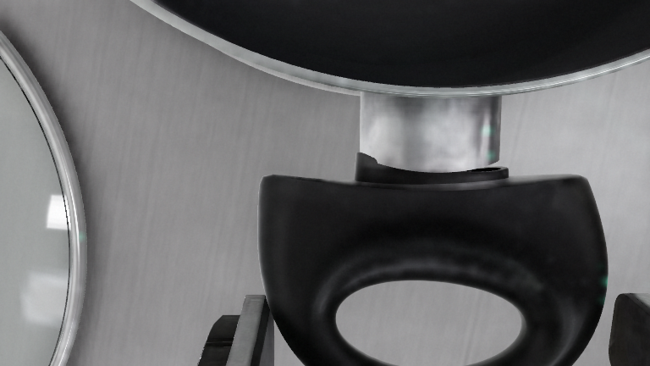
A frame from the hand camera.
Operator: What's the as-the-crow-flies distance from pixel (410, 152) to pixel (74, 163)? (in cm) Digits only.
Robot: 15.0
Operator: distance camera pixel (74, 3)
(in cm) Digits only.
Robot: 22.7
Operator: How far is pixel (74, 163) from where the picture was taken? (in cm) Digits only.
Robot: 23.4
